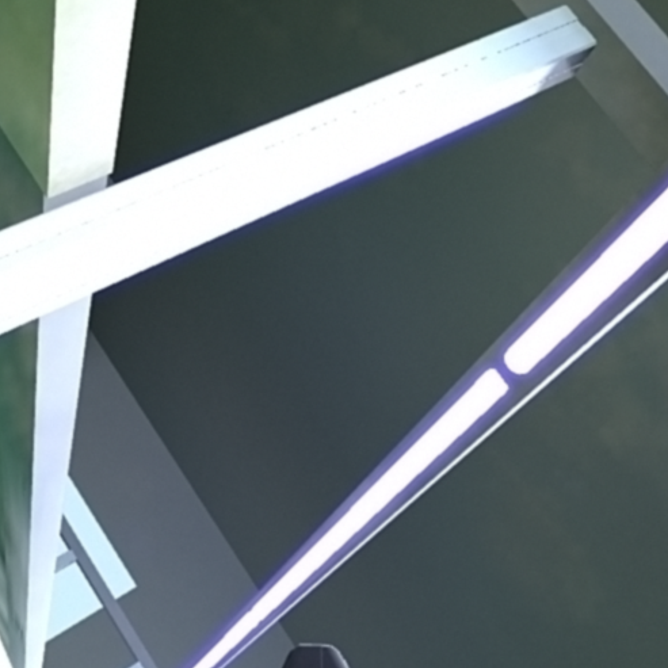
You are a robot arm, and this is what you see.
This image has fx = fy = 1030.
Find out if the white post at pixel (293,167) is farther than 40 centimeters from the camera yes
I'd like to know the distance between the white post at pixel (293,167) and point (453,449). about 57.6 centimeters
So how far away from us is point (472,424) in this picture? about 109.7 centimeters
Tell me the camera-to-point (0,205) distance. about 65.5 centimeters
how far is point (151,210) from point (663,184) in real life about 37.9 centimeters
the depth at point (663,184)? about 75.4 centimeters
